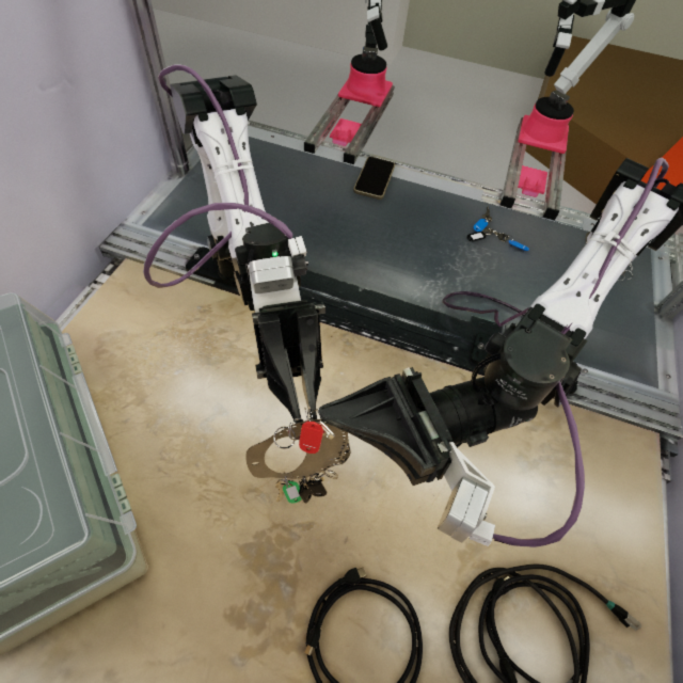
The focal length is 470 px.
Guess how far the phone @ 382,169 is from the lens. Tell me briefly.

The depth is 47.5 inches.

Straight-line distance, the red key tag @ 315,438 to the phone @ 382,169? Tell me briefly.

The distance is about 36.2 inches.

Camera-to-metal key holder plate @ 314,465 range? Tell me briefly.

The metal key holder plate @ 314,465 sits about 23.6 inches away.

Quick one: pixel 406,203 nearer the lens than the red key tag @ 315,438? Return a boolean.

false

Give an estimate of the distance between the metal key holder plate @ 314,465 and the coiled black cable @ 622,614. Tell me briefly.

My estimate is 19.4 inches.

